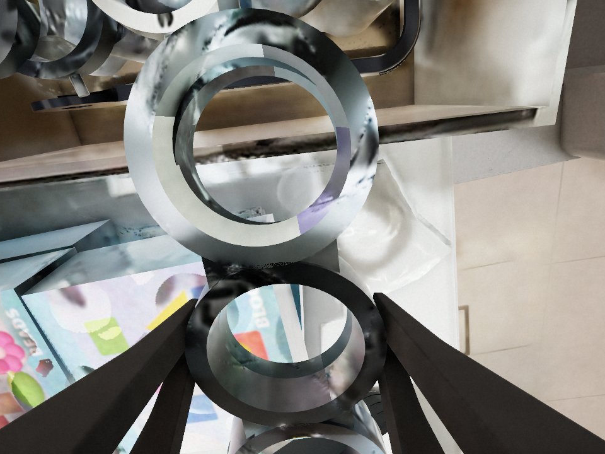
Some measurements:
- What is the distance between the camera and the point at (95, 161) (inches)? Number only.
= 5.0
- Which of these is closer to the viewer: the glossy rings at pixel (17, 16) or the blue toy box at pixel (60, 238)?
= glossy rings
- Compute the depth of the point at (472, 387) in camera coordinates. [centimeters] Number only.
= 6.2
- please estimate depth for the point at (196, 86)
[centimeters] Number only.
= 8.1
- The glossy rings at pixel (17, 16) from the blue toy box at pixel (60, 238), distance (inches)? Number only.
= 6.8
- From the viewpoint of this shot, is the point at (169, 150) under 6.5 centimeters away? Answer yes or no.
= No.
